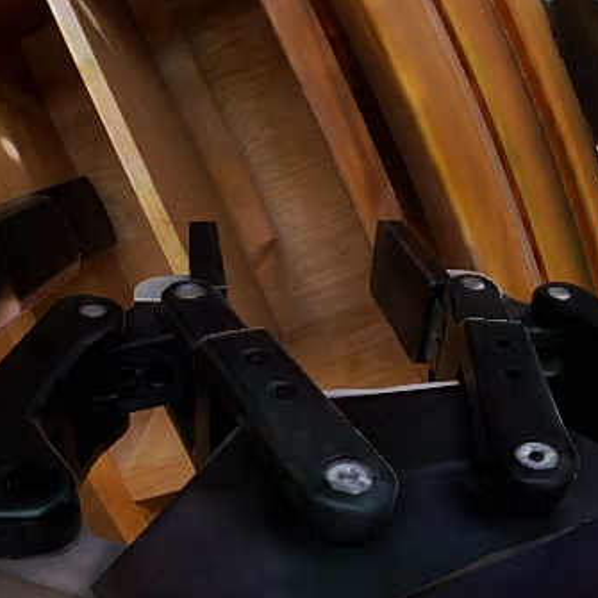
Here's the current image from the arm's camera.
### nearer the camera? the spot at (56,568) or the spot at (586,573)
The spot at (586,573)

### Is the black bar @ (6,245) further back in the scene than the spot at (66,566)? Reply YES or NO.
YES

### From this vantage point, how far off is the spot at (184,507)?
Roughly 7.6 centimetres

